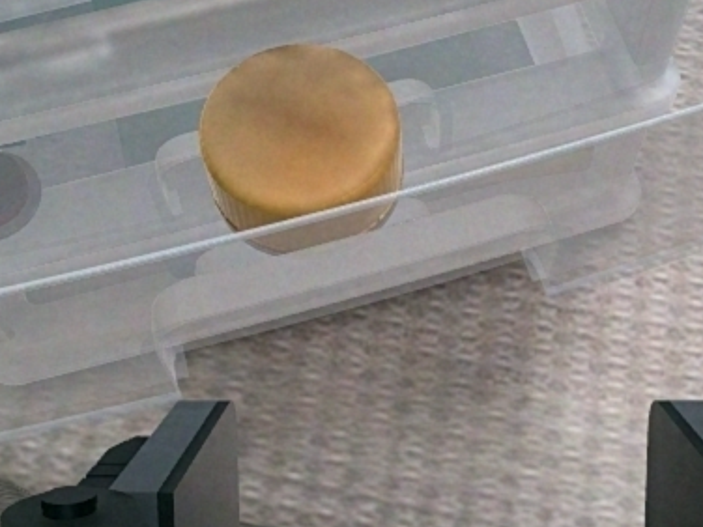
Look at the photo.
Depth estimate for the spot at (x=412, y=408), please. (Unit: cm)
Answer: 34.6 centimeters
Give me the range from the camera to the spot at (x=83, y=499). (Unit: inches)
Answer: 4.1 inches
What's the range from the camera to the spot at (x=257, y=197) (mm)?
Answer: 208 millimeters
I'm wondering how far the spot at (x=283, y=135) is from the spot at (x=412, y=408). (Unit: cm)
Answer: 15.2 centimeters
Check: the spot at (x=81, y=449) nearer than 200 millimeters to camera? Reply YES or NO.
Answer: NO
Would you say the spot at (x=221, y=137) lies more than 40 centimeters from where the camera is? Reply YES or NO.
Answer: NO
